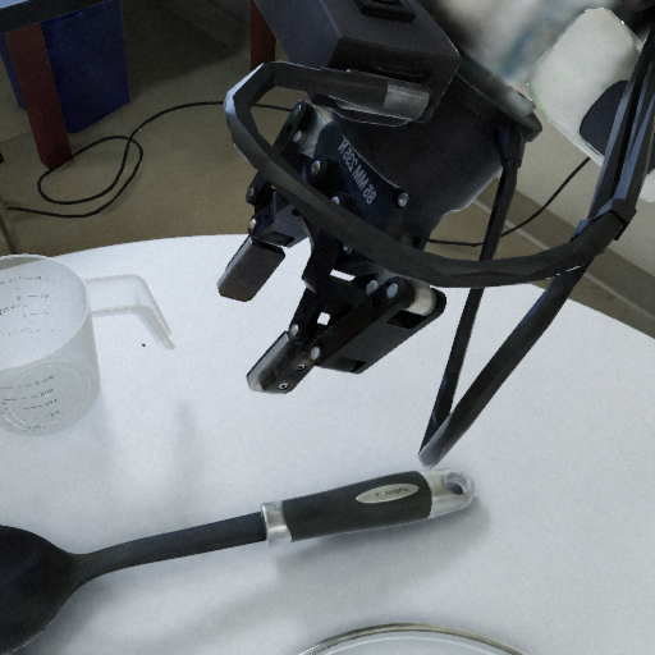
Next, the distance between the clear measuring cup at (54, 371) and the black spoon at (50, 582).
Around 10.9 centimeters.
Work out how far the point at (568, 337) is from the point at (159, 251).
Around 31.6 centimeters, point to point.
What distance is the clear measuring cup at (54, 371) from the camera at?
About 36.5 centimeters.
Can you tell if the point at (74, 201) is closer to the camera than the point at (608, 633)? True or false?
false
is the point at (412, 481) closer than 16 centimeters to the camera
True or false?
false
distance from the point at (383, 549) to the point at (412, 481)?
Close to 4.2 centimeters.
